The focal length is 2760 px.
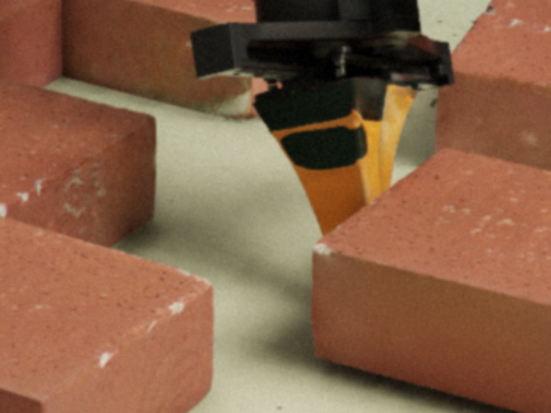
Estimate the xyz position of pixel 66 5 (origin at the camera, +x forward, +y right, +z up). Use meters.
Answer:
(1.378, -0.104, 0.100)

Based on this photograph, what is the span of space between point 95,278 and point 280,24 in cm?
12.9

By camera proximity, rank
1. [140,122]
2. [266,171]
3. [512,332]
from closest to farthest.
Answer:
1. [512,332]
2. [140,122]
3. [266,171]

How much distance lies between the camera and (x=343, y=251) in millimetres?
1088

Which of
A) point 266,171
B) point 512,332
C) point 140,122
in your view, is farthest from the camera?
point 266,171

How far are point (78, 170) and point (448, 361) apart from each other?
0.20 m

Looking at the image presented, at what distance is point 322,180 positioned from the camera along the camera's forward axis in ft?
3.77

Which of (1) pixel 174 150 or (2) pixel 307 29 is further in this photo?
(1) pixel 174 150

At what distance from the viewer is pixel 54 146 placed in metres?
1.19

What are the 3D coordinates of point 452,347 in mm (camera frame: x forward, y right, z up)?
(1076, 69, -55)

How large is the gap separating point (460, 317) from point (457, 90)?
0.765ft

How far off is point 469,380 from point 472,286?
0.04m

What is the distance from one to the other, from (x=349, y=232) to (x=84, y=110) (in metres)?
0.18

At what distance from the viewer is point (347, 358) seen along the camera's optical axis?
110.3 cm

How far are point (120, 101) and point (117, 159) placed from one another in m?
0.17

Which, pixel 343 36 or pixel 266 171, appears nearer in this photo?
pixel 343 36

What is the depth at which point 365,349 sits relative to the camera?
3.600 feet

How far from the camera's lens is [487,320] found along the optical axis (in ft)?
3.49

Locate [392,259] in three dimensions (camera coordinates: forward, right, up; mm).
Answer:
(1082, 46, -21)

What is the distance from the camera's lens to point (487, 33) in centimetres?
132.3

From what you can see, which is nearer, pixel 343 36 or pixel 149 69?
pixel 343 36

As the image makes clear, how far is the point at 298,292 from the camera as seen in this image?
1179mm

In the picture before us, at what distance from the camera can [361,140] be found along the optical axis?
1136 millimetres
